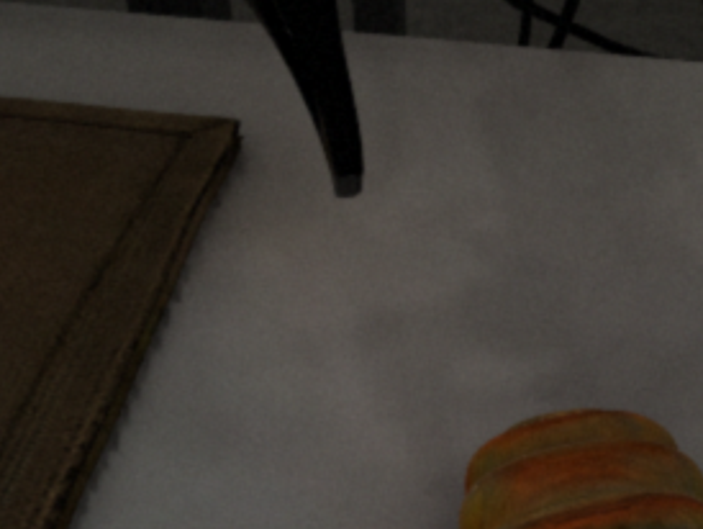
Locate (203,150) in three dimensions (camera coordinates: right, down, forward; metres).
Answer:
(-0.055, -0.043, 0.459)

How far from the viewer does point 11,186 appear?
43.8 centimetres

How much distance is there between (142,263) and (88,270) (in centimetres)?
1.7

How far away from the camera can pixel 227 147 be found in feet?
1.51

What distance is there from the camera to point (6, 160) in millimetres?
452

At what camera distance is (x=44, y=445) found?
0.35m

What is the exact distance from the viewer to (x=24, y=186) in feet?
1.44

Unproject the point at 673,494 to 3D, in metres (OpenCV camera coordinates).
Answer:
(0.079, 0.057, 0.281)

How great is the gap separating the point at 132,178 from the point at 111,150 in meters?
0.02

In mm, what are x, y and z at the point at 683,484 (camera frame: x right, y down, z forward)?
(84, 56, 288)

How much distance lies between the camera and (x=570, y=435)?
301mm

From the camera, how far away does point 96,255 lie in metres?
0.41

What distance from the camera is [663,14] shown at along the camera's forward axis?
2112 mm

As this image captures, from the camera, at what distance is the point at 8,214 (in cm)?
42.5

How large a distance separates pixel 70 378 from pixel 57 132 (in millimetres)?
133
